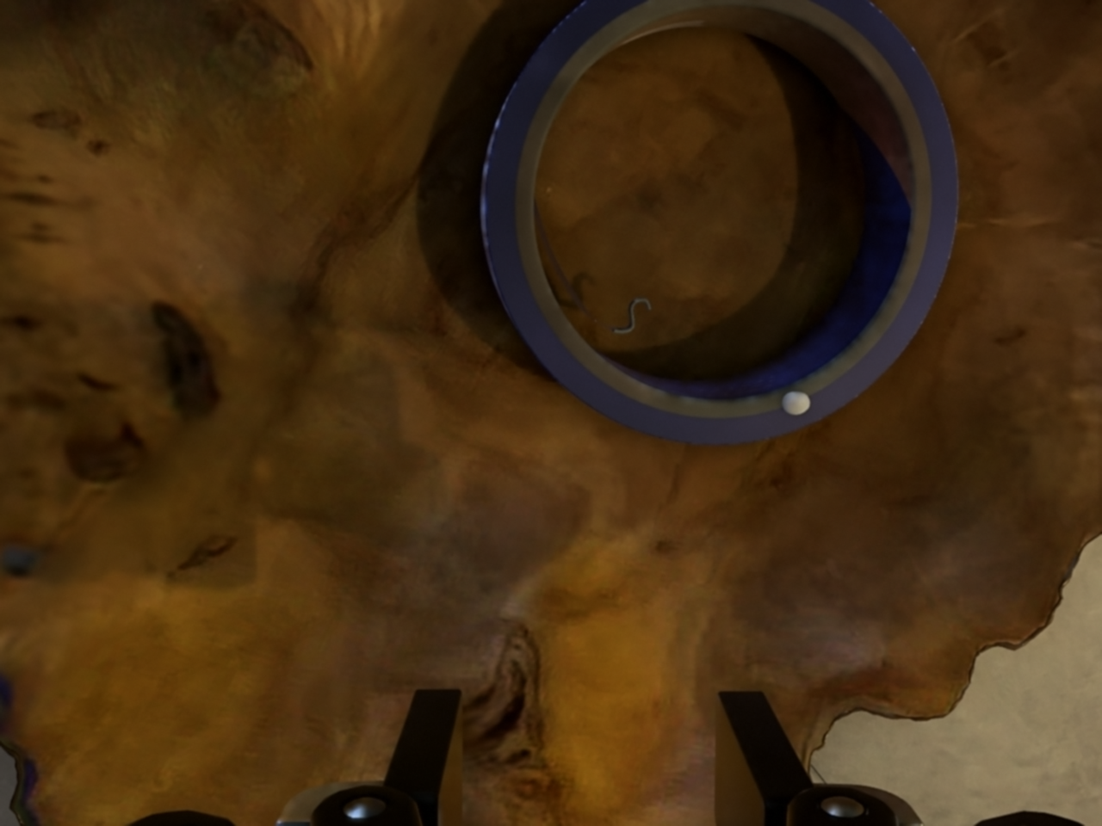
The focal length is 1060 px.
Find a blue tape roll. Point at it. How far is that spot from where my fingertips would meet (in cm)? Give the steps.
Where the fingertips would meet: pixel (588, 749), depth ≈ 16.3 cm
Blue tape roll: pixel (888, 272), depth ≈ 21.7 cm
Ahead = object depth - fingertip depth = 21.7 - 16.3 = 5.4 cm
Right of the fingertips ≈ 6.3 cm
Down from the fingertips ≈ -8.1 cm
Distance = √(ahead² + right² + down²) = √(5.4² + 6.3² + (-8.1)²) = 11.6 cm
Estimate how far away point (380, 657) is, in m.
0.228
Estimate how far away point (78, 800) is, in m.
0.204
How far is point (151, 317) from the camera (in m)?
0.207
